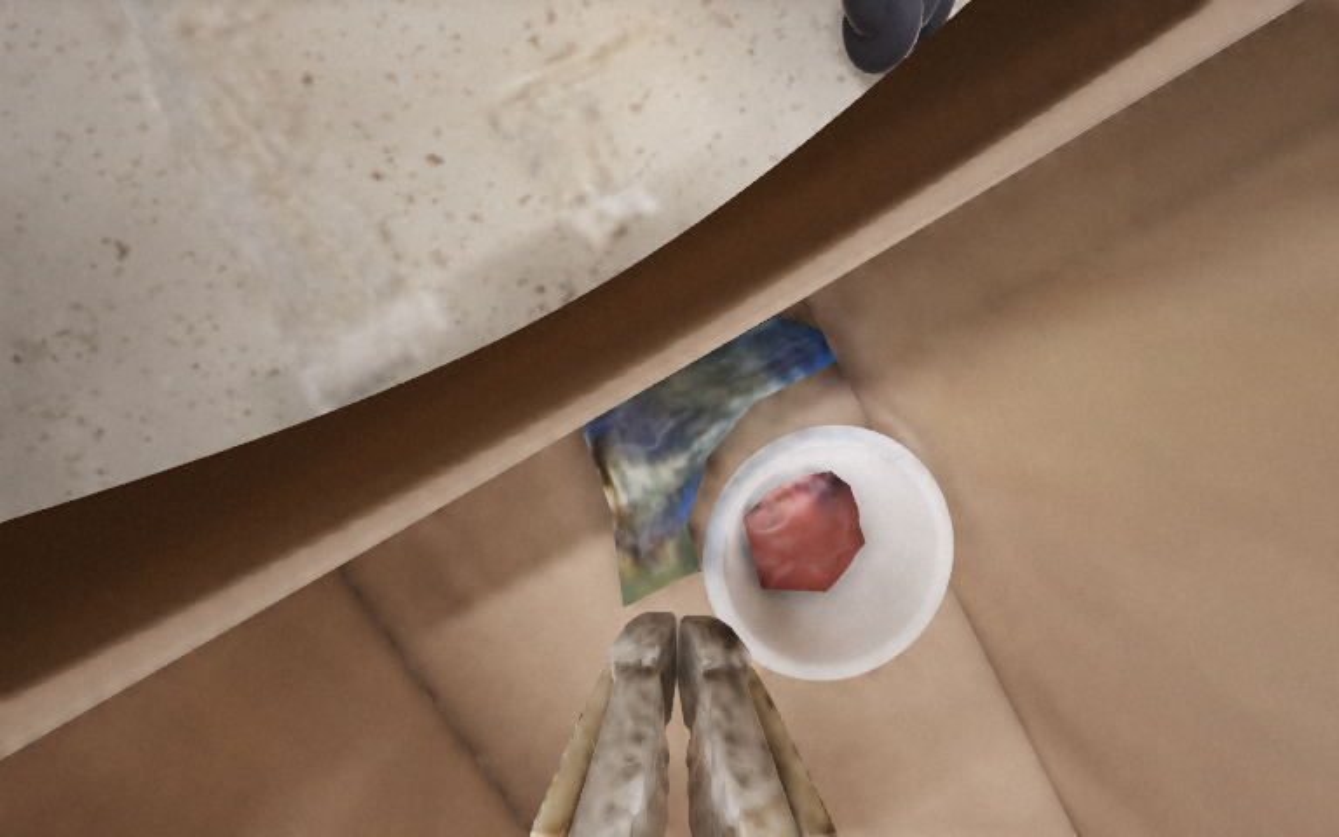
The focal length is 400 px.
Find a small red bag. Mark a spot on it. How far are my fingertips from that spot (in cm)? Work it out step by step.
Where the fingertips would meet: pixel (677, 616), depth ~ 10.8 cm
Small red bag: pixel (816, 546), depth ~ 23.7 cm
Forward = object depth - fingertip depth = 23.7 - 10.8 = 12.9 cm
Right of the fingertips ~ 8.5 cm
Down from the fingertips ~ 2.3 cm
Distance = sqrt(forward**2 + right**2 + down**2) = sqrt(12.9**2 + 8.5**2 + 2.3**2) = 15.6 cm
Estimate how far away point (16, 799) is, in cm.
10.9
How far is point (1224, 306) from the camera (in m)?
0.083
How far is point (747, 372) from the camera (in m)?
0.222
